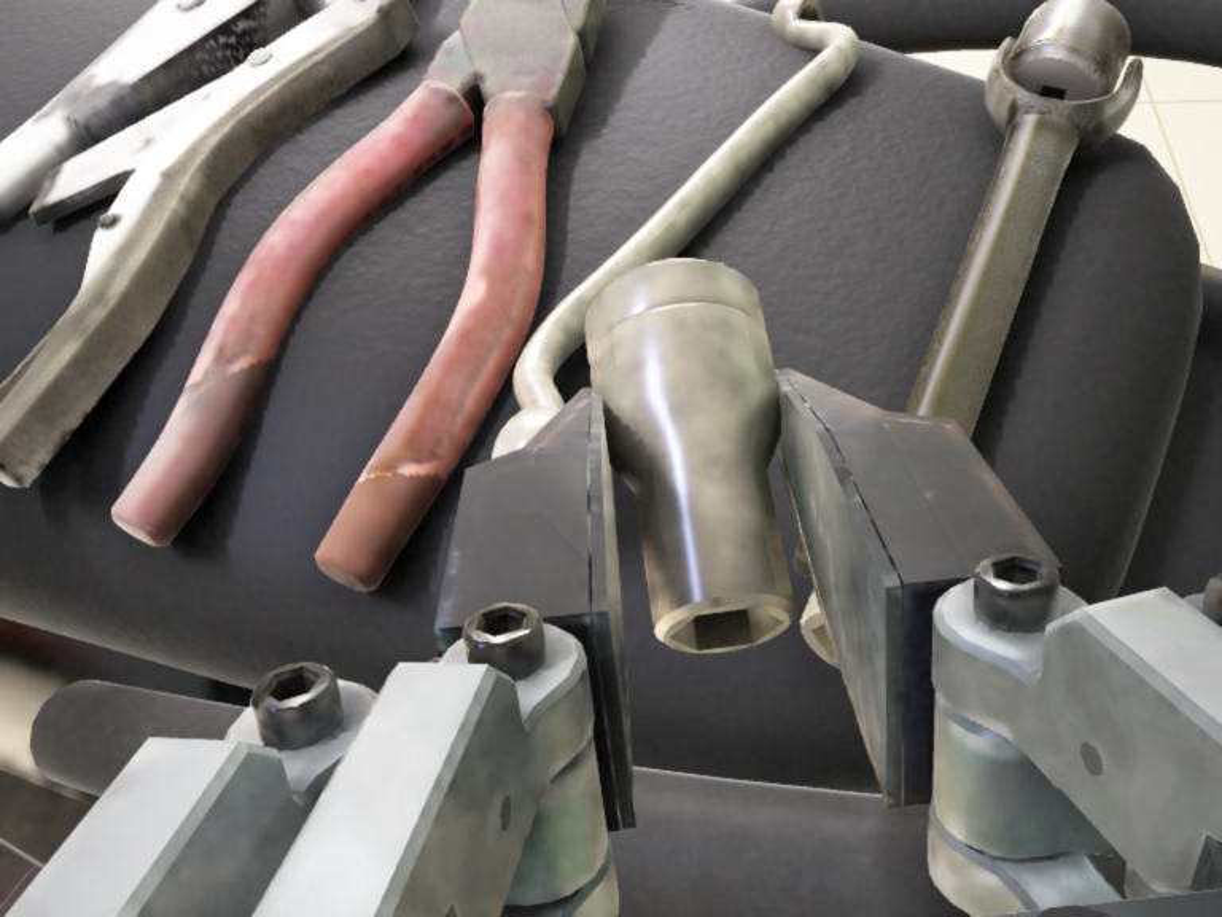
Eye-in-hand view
Query: What's the camera's distance to the silver wrench at x=538, y=397?
Result: Roughly 201 millimeters.
Query: Tell me the distance between the camera and the silver socket at x=707, y=535.
Result: Roughly 116 millimeters.
Query: Is the silver socket at x=707, y=535's width bigger than 40 millimeters?
Result: No.
